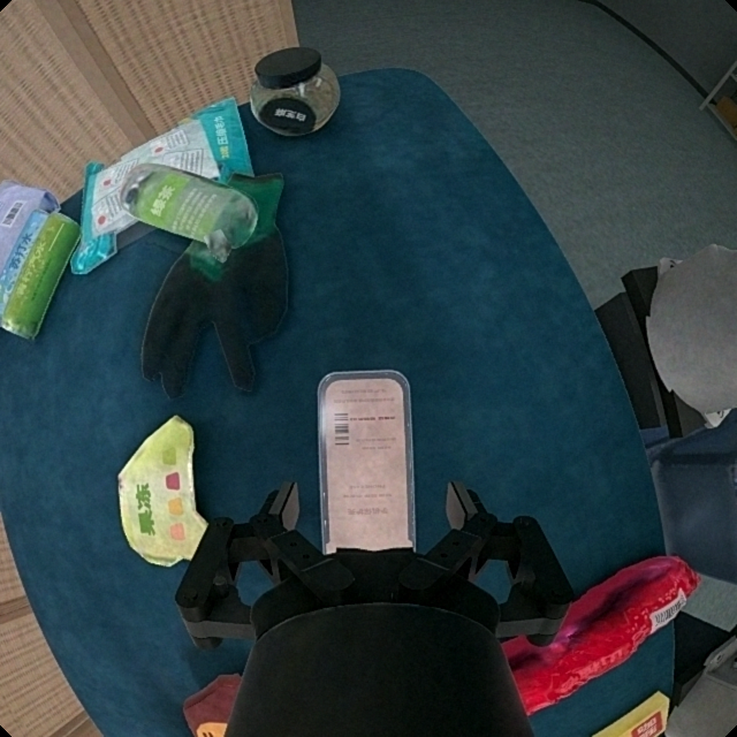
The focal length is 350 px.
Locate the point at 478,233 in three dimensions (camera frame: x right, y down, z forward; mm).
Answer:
(101, -124, 297)

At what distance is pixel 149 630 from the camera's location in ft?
0.735

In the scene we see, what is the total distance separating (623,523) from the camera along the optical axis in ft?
0.785

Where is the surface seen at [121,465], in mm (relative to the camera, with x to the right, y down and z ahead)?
(-224, 88, 258)

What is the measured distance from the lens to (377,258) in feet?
0.959

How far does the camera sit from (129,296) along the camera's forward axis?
11.50 inches

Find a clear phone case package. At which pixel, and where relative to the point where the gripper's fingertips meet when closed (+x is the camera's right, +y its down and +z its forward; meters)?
[348,477], offset (-0.017, 0.006, 0.050)

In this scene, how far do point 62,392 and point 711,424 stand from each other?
0.669 meters

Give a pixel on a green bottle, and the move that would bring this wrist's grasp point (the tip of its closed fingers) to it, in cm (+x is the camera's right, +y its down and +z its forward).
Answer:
[210,203], offset (-12.4, -19.9, 3.6)

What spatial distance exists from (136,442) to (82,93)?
0.857 m

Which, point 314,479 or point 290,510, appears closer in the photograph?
point 290,510

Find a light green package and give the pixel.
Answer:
(158,477)

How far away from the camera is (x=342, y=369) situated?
0.895 feet

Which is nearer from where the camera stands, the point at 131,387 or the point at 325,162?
the point at 131,387

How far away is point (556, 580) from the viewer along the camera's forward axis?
0.319 ft

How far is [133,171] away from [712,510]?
0.733 m

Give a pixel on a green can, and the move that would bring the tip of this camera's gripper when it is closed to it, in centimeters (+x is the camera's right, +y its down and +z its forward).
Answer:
(16, 312), offset (-38.6, -13.3, 4.9)

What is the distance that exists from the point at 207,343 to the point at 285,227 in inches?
4.96

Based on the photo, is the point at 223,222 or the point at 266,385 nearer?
the point at 223,222

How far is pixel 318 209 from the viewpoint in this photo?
12.00 inches

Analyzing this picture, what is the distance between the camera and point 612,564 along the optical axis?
23.1 cm
